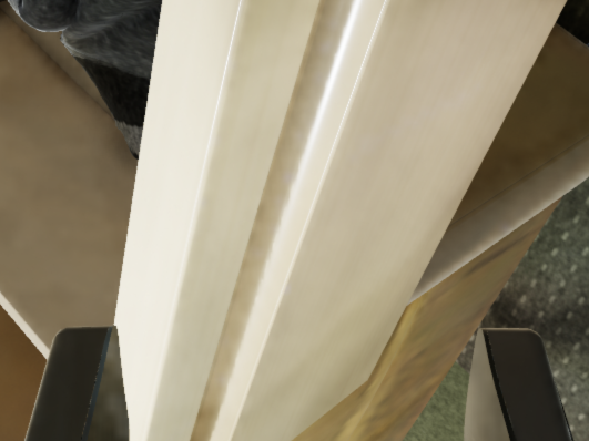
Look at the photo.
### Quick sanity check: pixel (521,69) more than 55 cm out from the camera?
no

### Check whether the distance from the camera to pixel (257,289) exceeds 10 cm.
yes

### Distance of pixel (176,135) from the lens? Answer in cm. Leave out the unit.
17.9

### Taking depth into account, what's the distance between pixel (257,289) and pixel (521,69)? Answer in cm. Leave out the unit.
10.0

